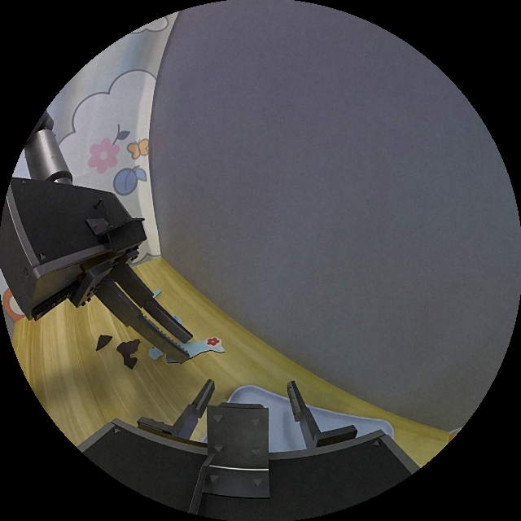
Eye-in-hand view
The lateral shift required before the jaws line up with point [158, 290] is 250 millimetres left.
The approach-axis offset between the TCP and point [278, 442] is 25 millimetres.
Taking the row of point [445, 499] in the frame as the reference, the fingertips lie above it.
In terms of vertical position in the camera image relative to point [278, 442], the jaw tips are further up.
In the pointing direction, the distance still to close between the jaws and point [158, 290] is 238 millimetres.
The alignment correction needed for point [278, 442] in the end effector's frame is 36 millimetres right and 126 millimetres down.
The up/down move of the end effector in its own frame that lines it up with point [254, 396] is 73 millimetres down.
